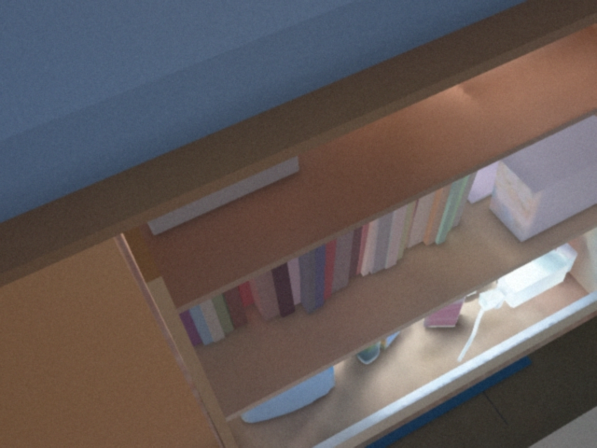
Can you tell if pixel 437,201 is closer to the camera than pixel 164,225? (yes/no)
no

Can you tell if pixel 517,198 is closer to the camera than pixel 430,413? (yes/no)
yes

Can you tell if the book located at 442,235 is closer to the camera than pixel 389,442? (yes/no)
yes

